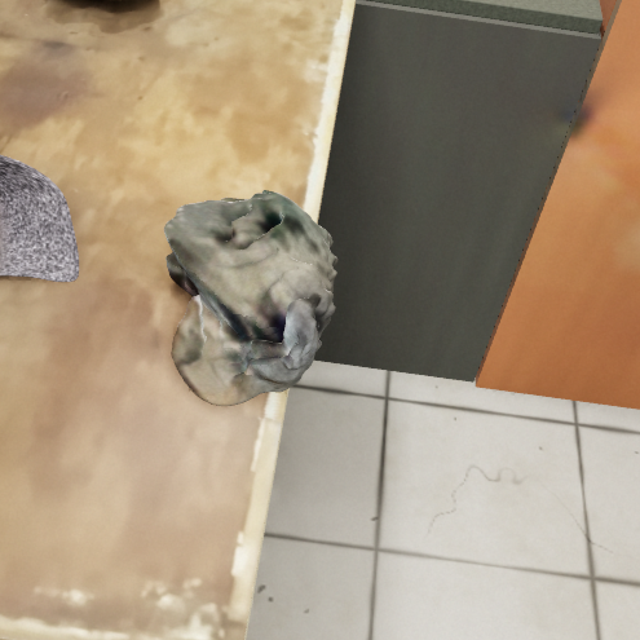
depth to the surface at column 568, row 321 (centimetres) = 124.8
closer: the surface at column 576, row 29 or the surface at column 495, row 411 = surface at column 576, row 29
larger camera distance the surface at column 332, row 472 or the surface at column 238, row 206 = surface at column 332, row 472
